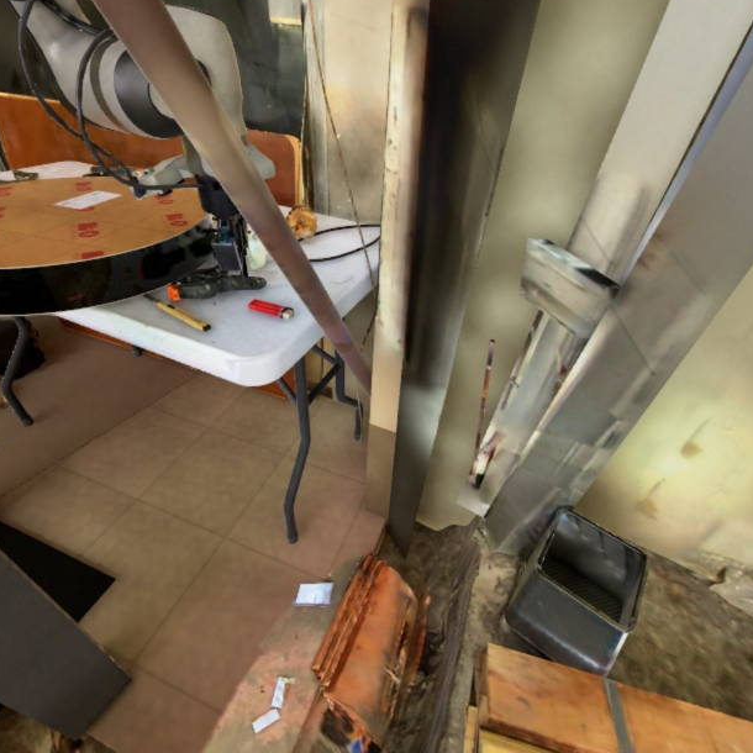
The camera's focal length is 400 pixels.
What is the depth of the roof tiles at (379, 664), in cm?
84.6
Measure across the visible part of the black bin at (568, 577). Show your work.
Physical span ≈ 24.5 cm
Edge pixels: (545, 655), (614, 534)
Apparent span = √((614 - 545)² + (655 - 534)²) = 139 px
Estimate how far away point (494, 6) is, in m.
0.432
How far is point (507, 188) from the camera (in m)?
0.630
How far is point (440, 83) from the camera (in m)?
0.512
